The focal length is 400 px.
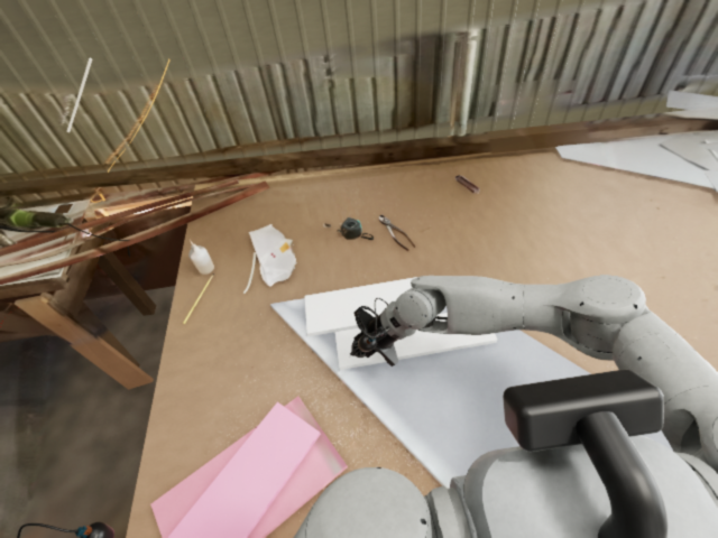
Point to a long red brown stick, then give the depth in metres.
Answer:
(27,271), 1.358 metres

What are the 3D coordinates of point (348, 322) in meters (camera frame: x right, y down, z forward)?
(-0.029, 0.145, 1.083)

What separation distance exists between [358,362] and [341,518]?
0.64m

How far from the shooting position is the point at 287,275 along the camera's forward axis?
1.24 metres

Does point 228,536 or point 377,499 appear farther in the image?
point 228,536

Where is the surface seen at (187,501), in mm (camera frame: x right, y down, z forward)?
(-363, 494, 843)

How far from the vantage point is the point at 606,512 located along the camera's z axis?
0.33 meters

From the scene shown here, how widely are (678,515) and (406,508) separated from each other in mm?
221

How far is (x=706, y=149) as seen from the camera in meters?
1.44

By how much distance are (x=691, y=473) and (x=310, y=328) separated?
0.85 metres

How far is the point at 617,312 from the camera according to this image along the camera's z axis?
58.0 centimetres

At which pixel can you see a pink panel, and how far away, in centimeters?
[227,510], 81.1 centimeters

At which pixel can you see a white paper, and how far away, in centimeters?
[274, 257], 131.1 centimeters

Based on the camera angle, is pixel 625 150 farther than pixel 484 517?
Yes

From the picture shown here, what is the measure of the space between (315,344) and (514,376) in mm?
505

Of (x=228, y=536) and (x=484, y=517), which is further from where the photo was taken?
(x=228, y=536)

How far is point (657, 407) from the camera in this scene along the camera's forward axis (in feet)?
1.07

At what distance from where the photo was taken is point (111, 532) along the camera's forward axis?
597 mm

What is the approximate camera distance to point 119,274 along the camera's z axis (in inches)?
75.02

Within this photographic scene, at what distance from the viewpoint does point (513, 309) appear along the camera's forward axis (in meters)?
0.68
